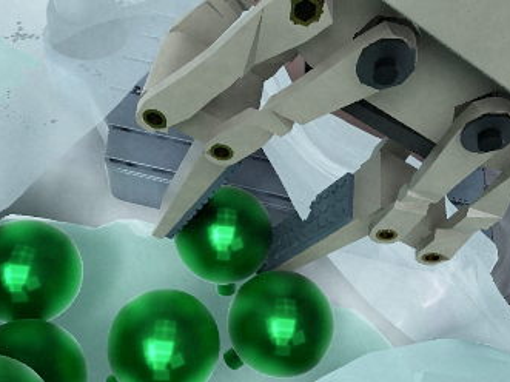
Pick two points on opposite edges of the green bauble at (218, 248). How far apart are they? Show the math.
Physical span ≈ 3.7 cm
Endpoints: (194, 275), (261, 203)
Span in pixels = sqrt((261 - 194)^2 + (275 - 203)^2) = 98 px
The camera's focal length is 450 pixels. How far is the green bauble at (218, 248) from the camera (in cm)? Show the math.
Distance from the camera = focal length * physical span / span in pixels = 450 * 3.7 / 98 = 17.0 cm
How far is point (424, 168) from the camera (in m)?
0.107
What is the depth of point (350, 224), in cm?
13.8
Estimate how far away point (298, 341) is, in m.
0.143
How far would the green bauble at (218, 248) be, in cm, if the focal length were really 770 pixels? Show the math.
Distance from the camera = focal length * physical span / span in pixels = 770 * 3.7 / 98 = 29.1 cm
